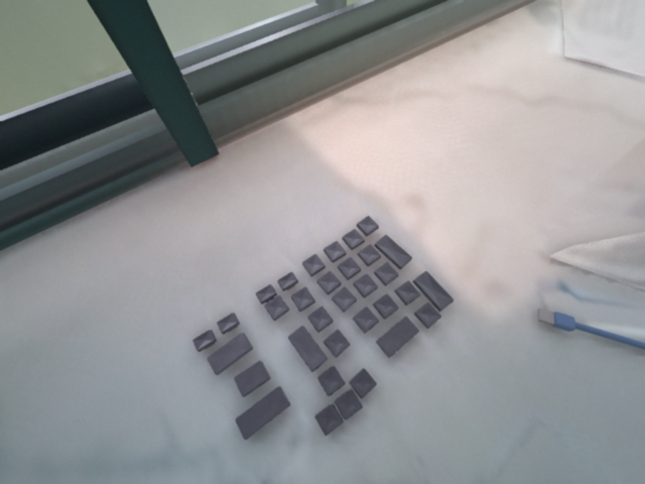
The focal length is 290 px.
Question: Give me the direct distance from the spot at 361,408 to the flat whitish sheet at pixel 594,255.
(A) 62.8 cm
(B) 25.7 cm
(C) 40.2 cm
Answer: B

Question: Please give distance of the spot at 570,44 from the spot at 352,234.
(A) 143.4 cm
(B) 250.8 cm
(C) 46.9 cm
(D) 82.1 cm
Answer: C

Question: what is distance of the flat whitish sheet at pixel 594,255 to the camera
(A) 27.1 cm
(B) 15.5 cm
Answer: A

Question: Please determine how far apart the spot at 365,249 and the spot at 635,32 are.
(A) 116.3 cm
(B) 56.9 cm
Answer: B

